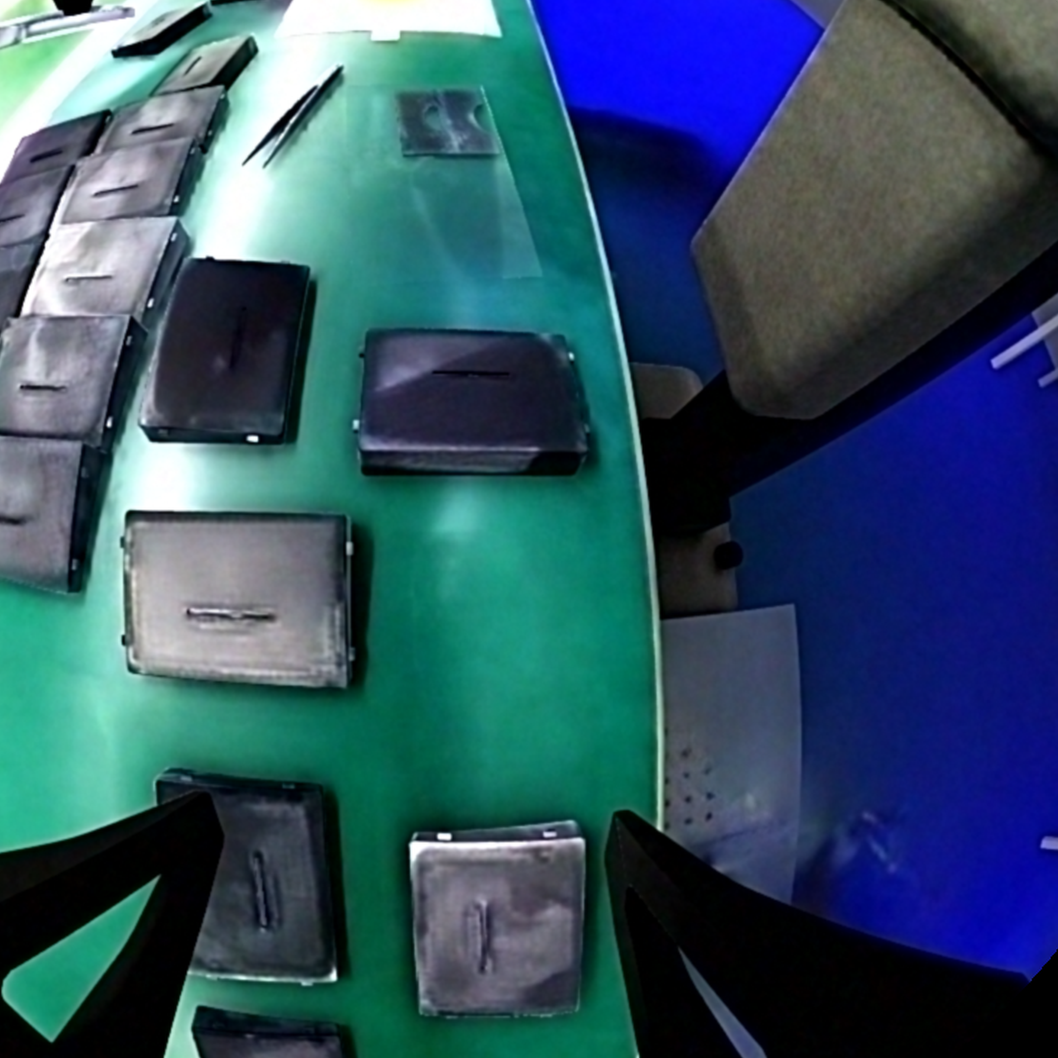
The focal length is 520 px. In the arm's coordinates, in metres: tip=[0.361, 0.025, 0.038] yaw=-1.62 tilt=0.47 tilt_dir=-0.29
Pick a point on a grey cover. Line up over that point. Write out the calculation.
Grey cover: pixel (216, 576)
Spot straight below the gripper: (404, 755)
Error right in the image ≈ -0.061 m
Error up in the image ≈ 0.055 m
Image right, in the arm's axes = (cos(yaw), sin(yaw)) = (cos(-1.62), sin(-1.62)) = (-0.049, -0.999)
Image up, in the arm's axes = (-sin(yaw), cos(yaw)) = (0.999, -0.049)
Move = error right × image right + error up × image up = -0.061 × (-0.049, -0.999) + 0.055 × (0.999, -0.049) = (0.058, 0.058) m
Target = tip + move = (0.361, 0.025) + (0.058, 0.058) = (0.419, 0.083) m
Length of the move = √(0.058² + 0.058²) = 0.082 m
Lined up before the move (within 0.02 m)? 0.082 ≥ 0.02, so no
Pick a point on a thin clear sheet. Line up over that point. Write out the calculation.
Thin clear sheet: pixel (416, 152)
Spot straight below the gripper: (404, 755)
Error right in the image ≈ -0.006 m, ignoring height (the point only appears right of the landing spot because of the viewpoint)
Error up in the image ≈ 0.270 m
Image right, in the arm's axes = (cos(yaw), sin(yaw)) = (cos(-1.62), sin(-1.62)) = (-0.049, -0.999)
Image up, in the arm's axes = (-sin(yaw), cos(yaw)) = (0.999, -0.049)
Move = error right × image right + error up × image up = -0.006 × (-0.049, -0.999) + 0.270 × (0.999, -0.049) = (0.270, -0.007) m
Target = tip + move = (0.361, 0.025) + (0.270, -0.007) = (0.631, 0.018) m
Length of the move = √(0.270² + (-0.007)²) = 0.270 m
Lined up before the move (within 0.02 m)? 0.270 ≥ 0.02, so no
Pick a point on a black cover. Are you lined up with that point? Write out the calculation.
Black cover: pixel (221, 60)
Spot straight below the gripper: (404, 755)
Error right in the image ≈ -0.144 m
Error up in the image ≈ 0.371 m
Image right, in the arm's axes = (cos(yaw), sin(yaw)) = (cos(-1.62), sin(-1.62)) = (-0.049, -0.999)
Image up, in the arm's axes = (-sin(yaw), cos(yaw)) = (0.999, -0.049)
Move = error right × image right + error up × image up = -0.144 × (-0.049, -0.999) + 0.371 × (0.999, -0.049) = (0.378, 0.126) m
Target = tip + move = (0.361, 0.025) + (0.378, 0.126) = (0.739, 0.151) m
Length of the move = √(0.378² + 0.126²) = 0.398 m
Lined up (within 0.02 m)? 0.398 ≥ 0.02, so no
